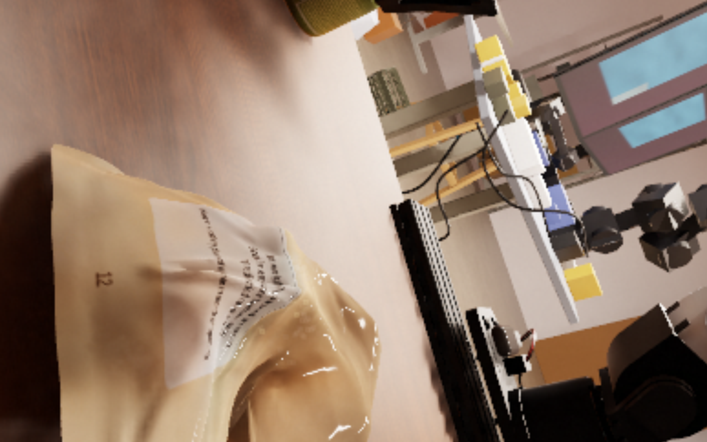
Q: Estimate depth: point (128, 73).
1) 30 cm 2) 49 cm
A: 1
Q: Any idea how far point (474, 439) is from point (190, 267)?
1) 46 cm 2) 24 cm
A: 1
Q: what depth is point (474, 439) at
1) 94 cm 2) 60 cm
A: 2
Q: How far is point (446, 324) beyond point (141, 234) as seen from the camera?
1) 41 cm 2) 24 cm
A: 1
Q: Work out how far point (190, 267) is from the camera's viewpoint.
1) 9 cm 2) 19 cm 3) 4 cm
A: 2
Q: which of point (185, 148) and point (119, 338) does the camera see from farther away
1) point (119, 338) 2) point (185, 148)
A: 2
